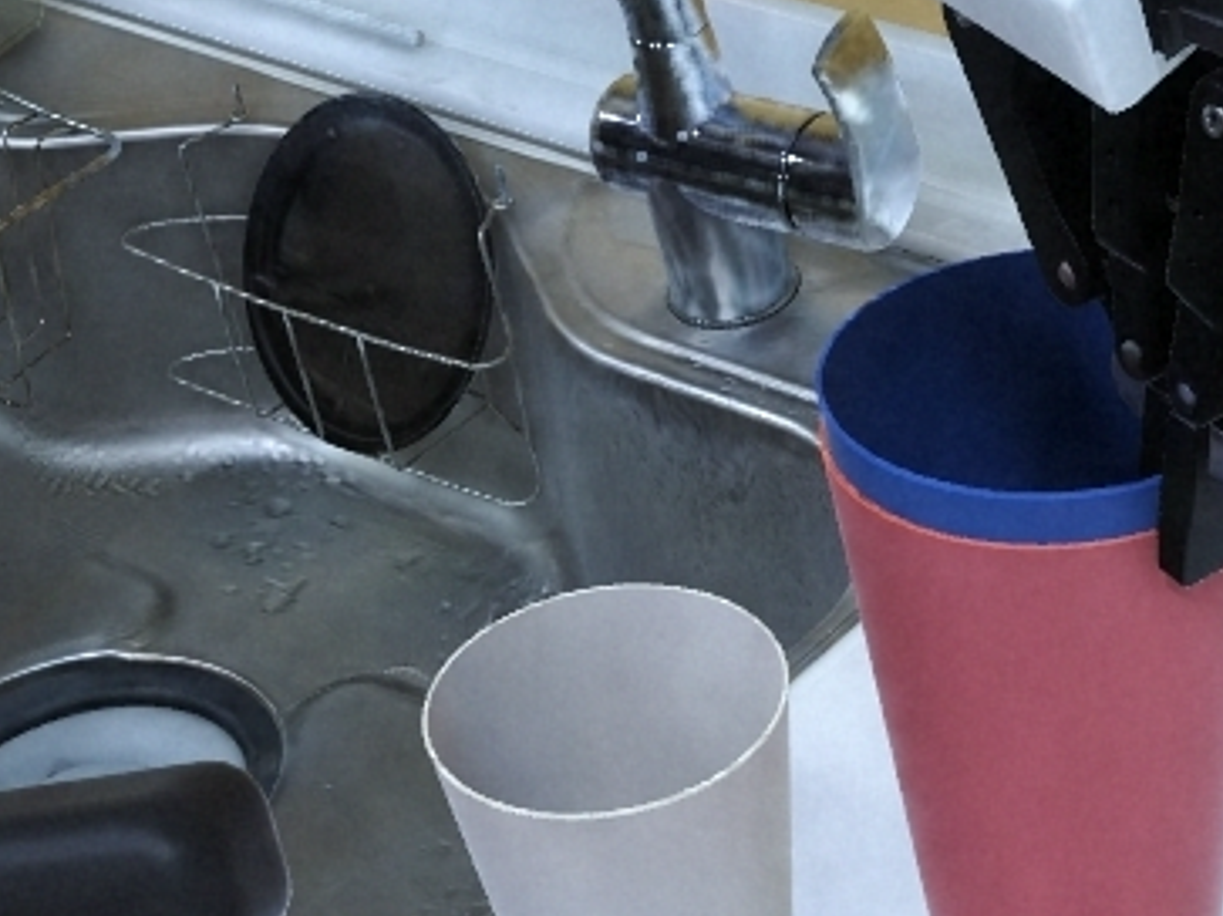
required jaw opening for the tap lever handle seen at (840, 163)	4.1 cm
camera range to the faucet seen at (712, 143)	107.0 cm
